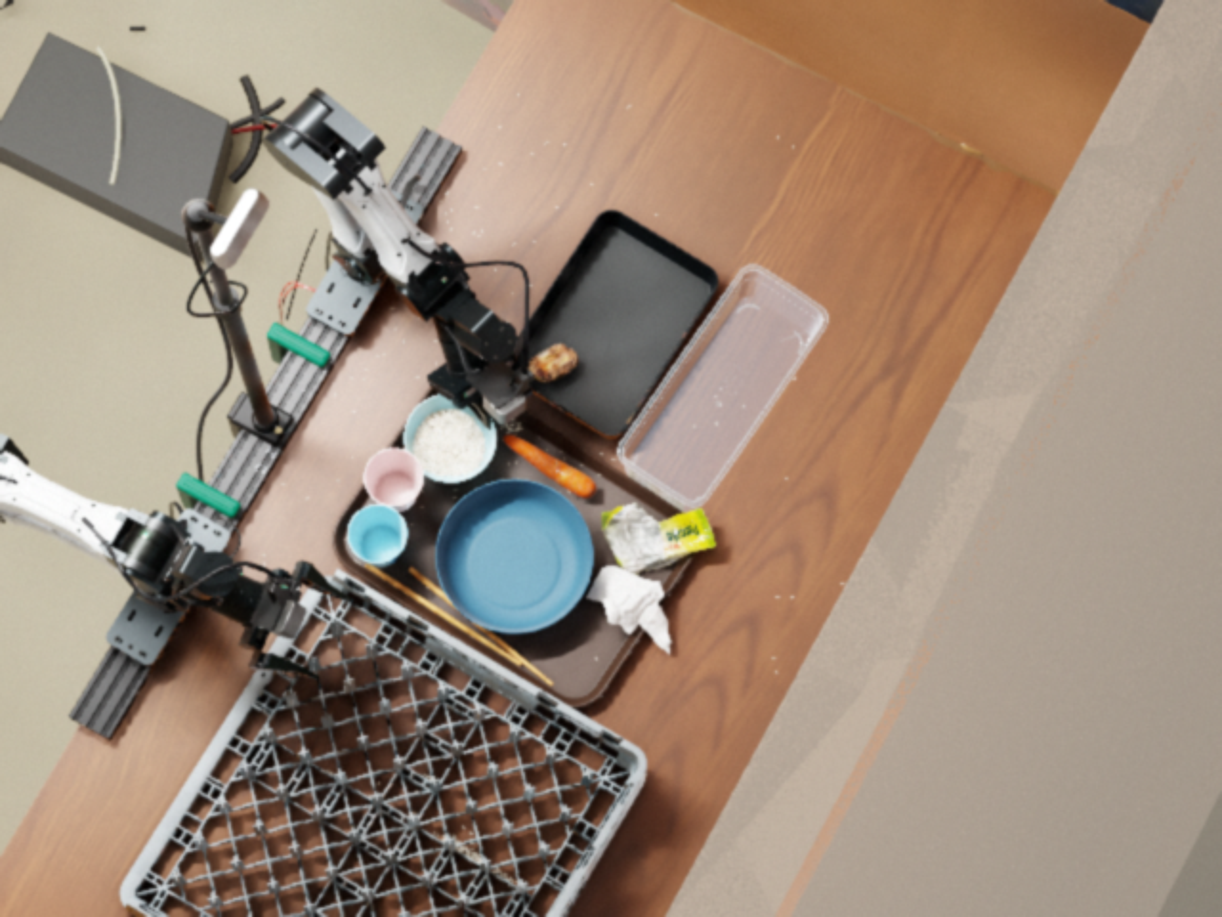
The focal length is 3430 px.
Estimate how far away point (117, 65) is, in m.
5.252
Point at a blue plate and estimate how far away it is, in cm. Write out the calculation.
Location: (491, 543)
Opposite edges: (458, 500), (568, 611)
Apparent span = √((568 - 458)² + (611 - 500)²) = 156 px
True span ≈ 20.0 cm
Distance = focal length · true span / apparent span = 3430 · 20.0 / 156 = 439.7 cm
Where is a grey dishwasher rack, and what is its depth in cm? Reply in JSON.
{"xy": [186, 799], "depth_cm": 431.4}
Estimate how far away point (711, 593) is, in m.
4.422
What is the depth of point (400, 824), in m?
4.337
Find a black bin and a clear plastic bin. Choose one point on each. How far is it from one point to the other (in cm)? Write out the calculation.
Black bin: pixel (646, 293), depth ≈ 451.1 cm
Clear plastic bin: pixel (726, 409), depth ≈ 447.7 cm
Offset in the image plane ≈ 18.6 cm
Depth offset = 451.1 - 447.7 = 3.4 cm
Total distance = √(offset in the image plane² + depth offset²) = √(18.6² + 3.4²) = 18.9 cm
